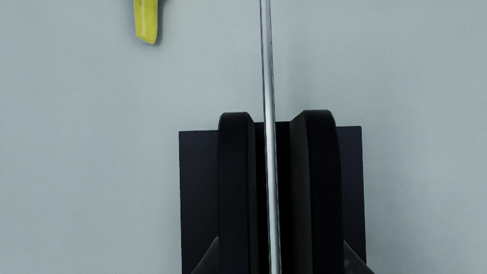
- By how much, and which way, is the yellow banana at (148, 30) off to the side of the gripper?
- 6.4cm to the left.
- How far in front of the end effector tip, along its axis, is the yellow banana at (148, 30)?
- 13.3cm.
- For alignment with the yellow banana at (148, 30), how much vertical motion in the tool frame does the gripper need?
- 5.1cm up.
